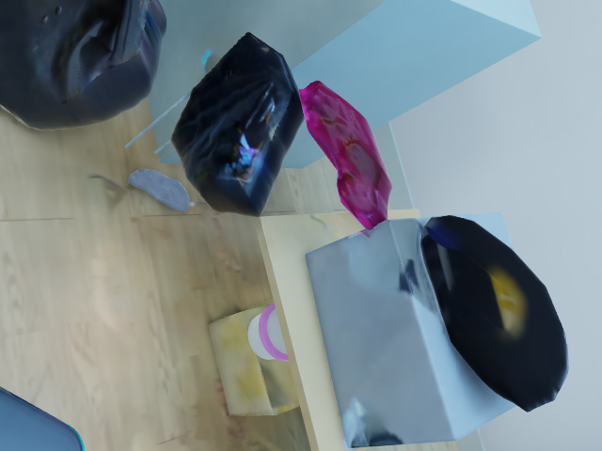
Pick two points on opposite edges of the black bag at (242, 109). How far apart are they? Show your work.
True span ≈ 26.4 cm
Opposite edges: (191, 184), (282, 54)
Span in the image = √((282 - 191)² + (184 - 54)²) = 159 px
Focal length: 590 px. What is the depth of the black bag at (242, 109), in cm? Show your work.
Depth = focal length × true span / span in the image = 590 × 26.4 / 159 = 98.0 cm
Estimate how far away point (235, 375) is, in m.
1.227
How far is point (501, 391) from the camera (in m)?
0.861
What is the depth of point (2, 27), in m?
1.056
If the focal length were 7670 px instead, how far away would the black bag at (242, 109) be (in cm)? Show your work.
Depth = focal length × true span / span in the image = 7670 × 26.4 / 159 = 1273.5 cm
